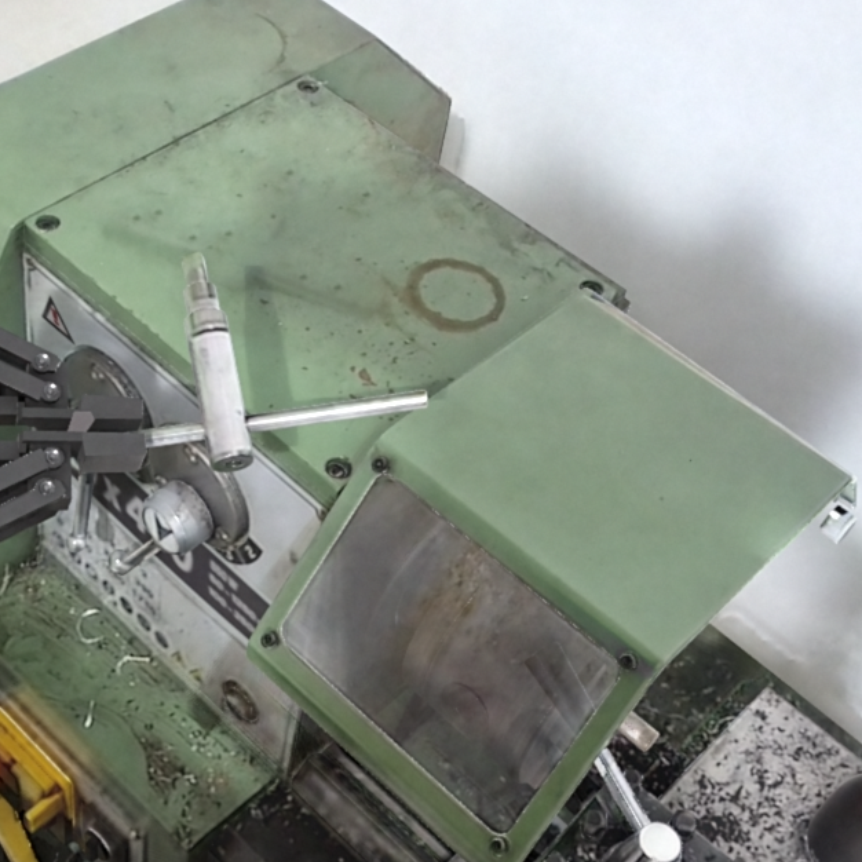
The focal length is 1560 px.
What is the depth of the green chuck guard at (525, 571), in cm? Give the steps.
Physical size: about 19.8 cm
Edge pixels: (354, 758), (708, 373)
Size in pixels = sqrt((708 - 354)^2 + (758 - 373)^2) = 523 px
Distance from the camera = focal length * physical size / size in pixels = 1560 * 19.8 / 523 = 59.1 cm
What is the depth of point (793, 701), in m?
1.018
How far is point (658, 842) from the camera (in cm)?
57.3
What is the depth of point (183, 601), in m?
0.734
